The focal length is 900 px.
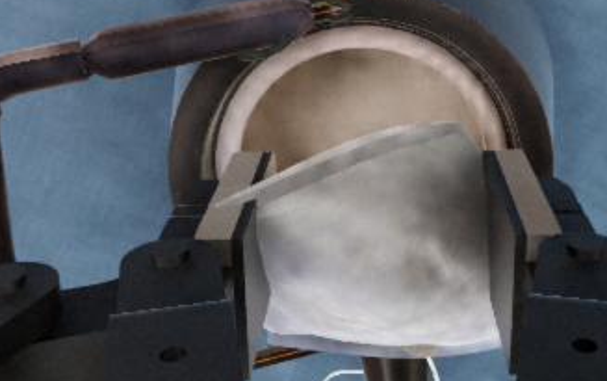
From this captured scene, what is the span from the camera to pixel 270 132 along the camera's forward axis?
0.772 ft

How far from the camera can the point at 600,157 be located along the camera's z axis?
9.32 inches

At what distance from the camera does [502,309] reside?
136 millimetres

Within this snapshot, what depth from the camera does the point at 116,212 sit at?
0.834ft

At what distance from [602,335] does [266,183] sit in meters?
0.06

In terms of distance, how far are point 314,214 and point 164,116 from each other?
0.11 m

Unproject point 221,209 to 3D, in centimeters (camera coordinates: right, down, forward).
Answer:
(-1.1, 0.2, 13.4)

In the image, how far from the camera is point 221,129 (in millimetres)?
188

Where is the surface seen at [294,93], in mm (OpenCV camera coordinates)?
(-2, -25, 231)

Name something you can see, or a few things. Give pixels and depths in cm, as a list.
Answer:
- tea bag [416, 231]: 14.4 cm

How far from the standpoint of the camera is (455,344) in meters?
0.16

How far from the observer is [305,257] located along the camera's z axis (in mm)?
139

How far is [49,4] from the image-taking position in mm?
233
